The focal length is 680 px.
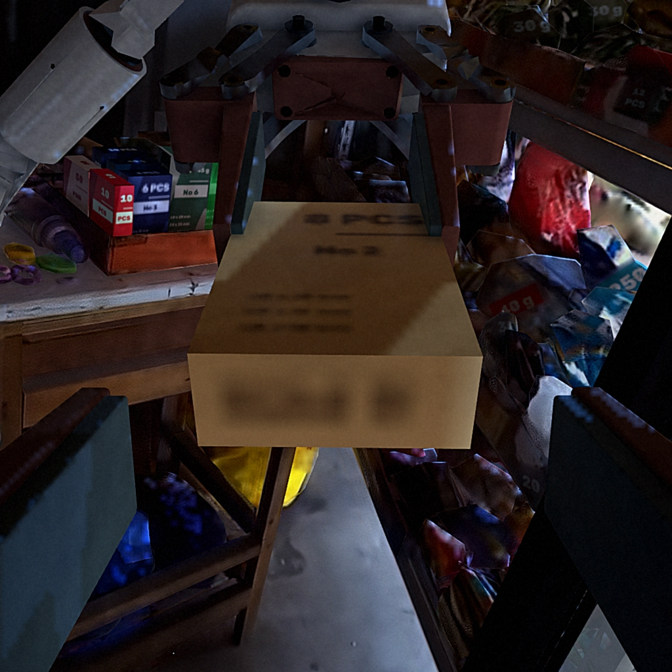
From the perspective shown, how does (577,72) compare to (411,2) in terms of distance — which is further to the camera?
(577,72)

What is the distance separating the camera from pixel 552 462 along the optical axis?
0.101 metres

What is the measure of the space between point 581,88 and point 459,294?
629mm

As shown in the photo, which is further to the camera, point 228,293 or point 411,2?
point 411,2

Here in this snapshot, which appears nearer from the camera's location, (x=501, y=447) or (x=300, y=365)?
(x=300, y=365)

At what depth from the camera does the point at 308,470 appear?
5.177 ft

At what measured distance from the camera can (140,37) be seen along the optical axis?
1.384 ft

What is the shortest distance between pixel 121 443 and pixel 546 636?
1.101 feet

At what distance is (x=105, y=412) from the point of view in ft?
0.308

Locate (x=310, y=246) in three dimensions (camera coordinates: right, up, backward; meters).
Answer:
(-0.006, 0.022, -0.167)

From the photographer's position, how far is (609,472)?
0.080 metres

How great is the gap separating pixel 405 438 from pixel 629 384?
0.220 meters

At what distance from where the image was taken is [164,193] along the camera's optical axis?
75.3cm

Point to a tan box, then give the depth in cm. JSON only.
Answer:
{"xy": [384, 319], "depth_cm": 13.5}

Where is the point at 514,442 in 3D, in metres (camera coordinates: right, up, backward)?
(0.182, -0.109, -0.692)

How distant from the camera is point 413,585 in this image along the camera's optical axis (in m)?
1.018

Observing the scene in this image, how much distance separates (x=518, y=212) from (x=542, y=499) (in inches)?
28.68

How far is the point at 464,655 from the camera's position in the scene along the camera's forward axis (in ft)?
2.816
